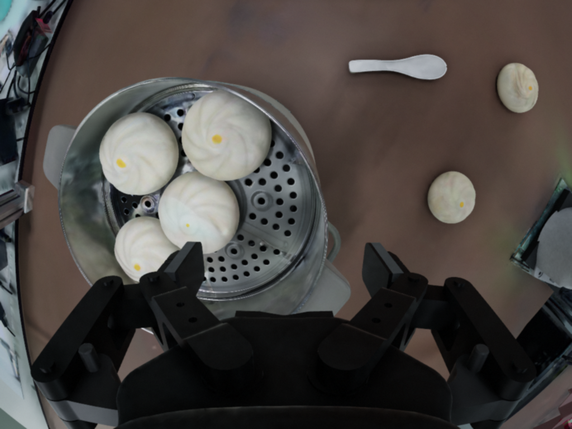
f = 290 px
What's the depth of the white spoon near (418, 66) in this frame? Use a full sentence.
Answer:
The z-distance from the camera to the white spoon near (418, 66) is 13.5 inches.
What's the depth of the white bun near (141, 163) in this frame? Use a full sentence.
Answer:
The z-distance from the camera to the white bun near (141, 163) is 8.9 inches.
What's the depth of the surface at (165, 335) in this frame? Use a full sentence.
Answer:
The z-distance from the camera to the surface at (165, 335) is 3.3 inches.
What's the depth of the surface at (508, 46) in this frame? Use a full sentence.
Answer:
The z-distance from the camera to the surface at (508, 46) is 12.5 inches.
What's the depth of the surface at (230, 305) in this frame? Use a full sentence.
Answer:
The z-distance from the camera to the surface at (230, 305) is 12.5 inches.
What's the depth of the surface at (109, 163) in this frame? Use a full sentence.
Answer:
The z-distance from the camera to the surface at (109, 163) is 8.9 inches.
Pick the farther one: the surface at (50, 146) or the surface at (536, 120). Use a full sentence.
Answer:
Comparing the surface at (536, 120) and the surface at (50, 146), the more distant object is the surface at (536, 120).
